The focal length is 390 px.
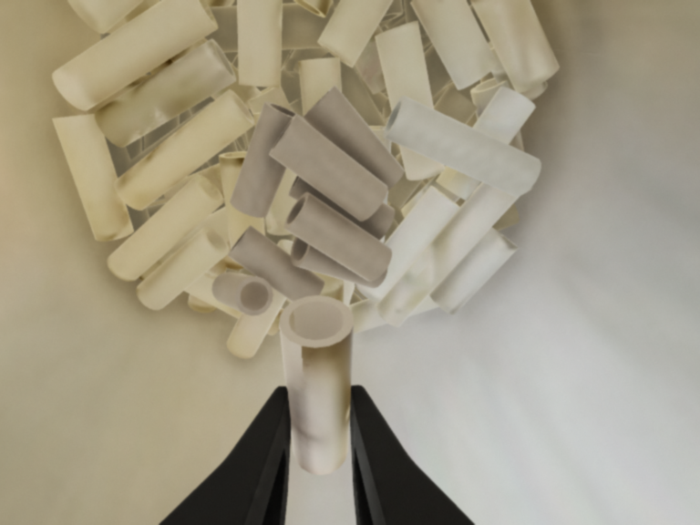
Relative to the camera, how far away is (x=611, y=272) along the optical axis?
0.152 metres

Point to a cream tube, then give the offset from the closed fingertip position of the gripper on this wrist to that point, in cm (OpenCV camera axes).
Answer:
(189,145), offset (-6.0, -8.7, 5.5)

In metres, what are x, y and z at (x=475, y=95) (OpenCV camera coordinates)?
(0.057, -0.077, 0.183)

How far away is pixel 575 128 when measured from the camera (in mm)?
170

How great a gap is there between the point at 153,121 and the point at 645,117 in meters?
0.181

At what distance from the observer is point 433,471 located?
0.167 meters

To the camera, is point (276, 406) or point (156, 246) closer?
point (276, 406)

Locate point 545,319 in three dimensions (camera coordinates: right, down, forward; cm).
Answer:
(8.4, 2.5, 17.4)

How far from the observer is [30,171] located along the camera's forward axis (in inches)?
6.01

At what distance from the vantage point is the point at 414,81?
0.156 meters

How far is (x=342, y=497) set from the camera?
0.545ft

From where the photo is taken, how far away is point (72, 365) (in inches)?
5.99

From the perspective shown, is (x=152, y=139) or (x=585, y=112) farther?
(x=152, y=139)

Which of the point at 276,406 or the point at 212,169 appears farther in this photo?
the point at 212,169

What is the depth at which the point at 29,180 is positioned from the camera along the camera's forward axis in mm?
152

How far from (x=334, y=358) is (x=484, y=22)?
14.5cm

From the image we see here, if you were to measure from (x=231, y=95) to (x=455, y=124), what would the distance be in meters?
0.091

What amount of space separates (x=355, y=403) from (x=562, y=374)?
10.7 centimetres
